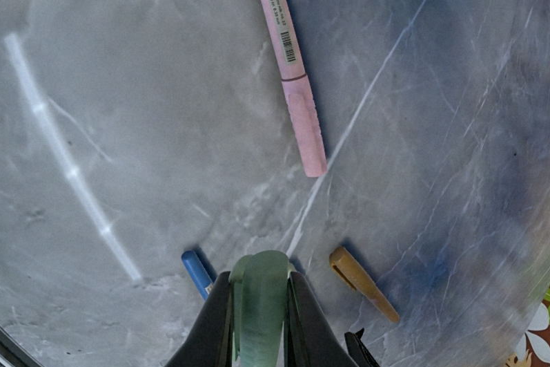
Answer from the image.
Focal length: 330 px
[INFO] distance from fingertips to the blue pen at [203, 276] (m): 0.112
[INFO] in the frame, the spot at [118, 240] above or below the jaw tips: above
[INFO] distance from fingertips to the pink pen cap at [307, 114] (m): 0.092
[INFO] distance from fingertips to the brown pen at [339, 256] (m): 0.132
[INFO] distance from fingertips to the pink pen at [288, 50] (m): 0.106
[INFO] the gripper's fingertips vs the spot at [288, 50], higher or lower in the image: lower
